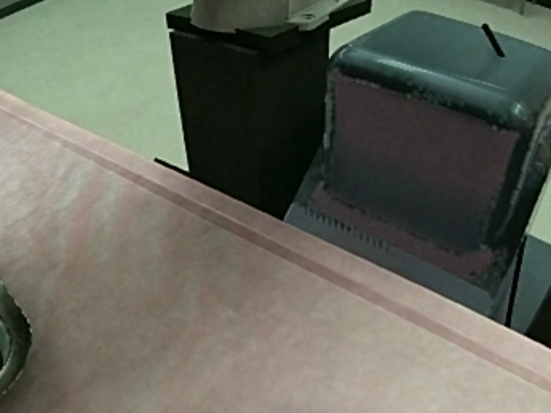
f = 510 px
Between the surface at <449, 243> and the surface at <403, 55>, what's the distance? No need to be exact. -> The distance is about 0.19 m.
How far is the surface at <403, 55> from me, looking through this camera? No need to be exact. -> About 0.44 m from the camera.
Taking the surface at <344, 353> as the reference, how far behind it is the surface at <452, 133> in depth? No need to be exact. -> By about 0.18 m.
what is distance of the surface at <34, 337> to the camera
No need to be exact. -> 0.25 m or so.
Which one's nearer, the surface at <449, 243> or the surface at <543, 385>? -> Closer: the surface at <543, 385>
